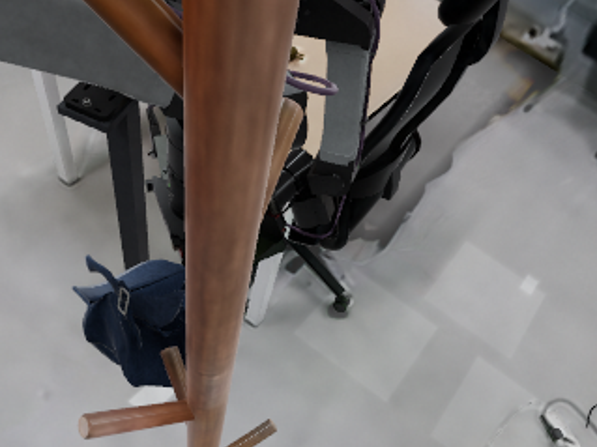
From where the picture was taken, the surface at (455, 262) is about 2.14 m away.
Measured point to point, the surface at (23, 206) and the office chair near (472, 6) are 1.57 m apart.
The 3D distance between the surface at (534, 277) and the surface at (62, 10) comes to 2.22 m.
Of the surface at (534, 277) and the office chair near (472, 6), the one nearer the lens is the office chair near (472, 6).
